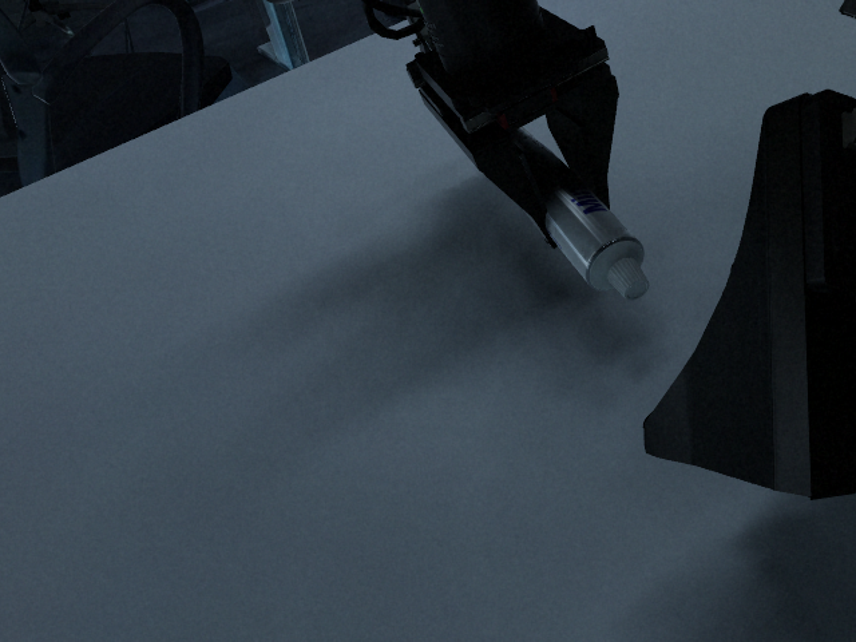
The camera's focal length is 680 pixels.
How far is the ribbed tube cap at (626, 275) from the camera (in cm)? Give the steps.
Real size ≈ 2.1 cm
Endpoints: (614, 263), (644, 293)
Size in the image = sqrt((644 - 614)^2 + (293 - 263)^2) = 42 px
Distance from the camera = focal length * real size / size in the image = 680 * 2.1 / 42 = 34.0 cm
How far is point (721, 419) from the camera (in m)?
0.199
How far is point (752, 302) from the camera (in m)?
0.183
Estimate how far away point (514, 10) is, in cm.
32.6
